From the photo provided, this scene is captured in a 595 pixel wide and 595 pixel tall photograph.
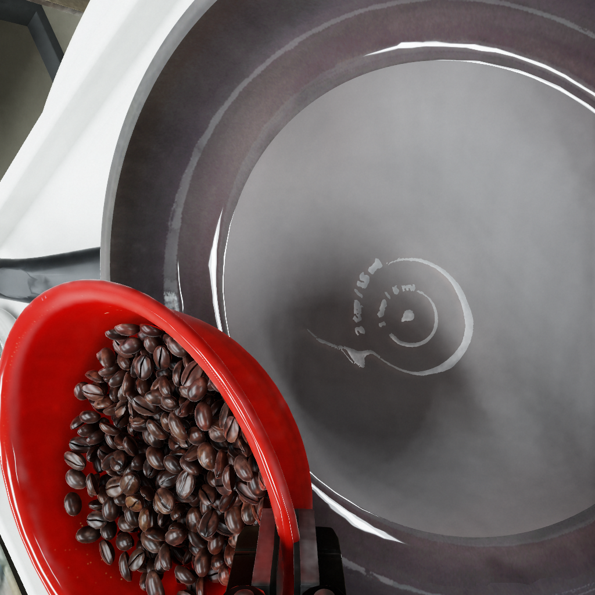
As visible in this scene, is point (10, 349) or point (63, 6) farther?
point (63, 6)

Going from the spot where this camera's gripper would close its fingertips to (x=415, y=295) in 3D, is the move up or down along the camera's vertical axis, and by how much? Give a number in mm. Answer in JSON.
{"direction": "up", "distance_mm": 79}

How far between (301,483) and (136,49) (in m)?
0.267

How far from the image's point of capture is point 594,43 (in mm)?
188

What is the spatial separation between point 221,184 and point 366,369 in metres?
0.129

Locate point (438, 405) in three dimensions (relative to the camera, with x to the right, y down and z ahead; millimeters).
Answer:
(67, 51, 253)

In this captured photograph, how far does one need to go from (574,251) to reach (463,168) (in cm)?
5.6

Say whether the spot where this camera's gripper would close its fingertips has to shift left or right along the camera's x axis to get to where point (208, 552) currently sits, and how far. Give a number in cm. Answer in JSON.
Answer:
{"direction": "left", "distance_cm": 3.5}

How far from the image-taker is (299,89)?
26.2cm

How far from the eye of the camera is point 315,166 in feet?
0.875

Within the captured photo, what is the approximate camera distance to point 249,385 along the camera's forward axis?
0.580 ft

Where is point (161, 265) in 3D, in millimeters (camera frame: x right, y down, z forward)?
(-79, -19, 309)

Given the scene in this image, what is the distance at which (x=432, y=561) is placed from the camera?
0.871 feet

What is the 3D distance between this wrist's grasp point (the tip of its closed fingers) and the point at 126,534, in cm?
10.4

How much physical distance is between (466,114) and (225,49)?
0.112 metres

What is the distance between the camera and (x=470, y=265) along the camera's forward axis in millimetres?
233

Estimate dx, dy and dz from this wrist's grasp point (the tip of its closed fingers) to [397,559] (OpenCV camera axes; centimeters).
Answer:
(5.5, 5.7, 9.9)

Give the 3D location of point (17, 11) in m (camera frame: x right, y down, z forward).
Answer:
(-0.755, -0.772, 1.441)

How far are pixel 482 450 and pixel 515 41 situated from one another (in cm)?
17.3

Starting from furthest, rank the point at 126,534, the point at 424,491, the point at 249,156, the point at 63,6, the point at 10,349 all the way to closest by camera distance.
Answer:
the point at 63,6 → the point at 249,156 → the point at 424,491 → the point at 126,534 → the point at 10,349

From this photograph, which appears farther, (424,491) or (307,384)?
(307,384)

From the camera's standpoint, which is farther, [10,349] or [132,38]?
[132,38]

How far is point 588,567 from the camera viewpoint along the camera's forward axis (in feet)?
0.724

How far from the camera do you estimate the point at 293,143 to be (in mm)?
272

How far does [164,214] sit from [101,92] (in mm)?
102

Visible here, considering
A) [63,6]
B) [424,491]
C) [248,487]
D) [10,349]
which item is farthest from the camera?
[63,6]

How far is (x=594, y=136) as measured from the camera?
0.655ft
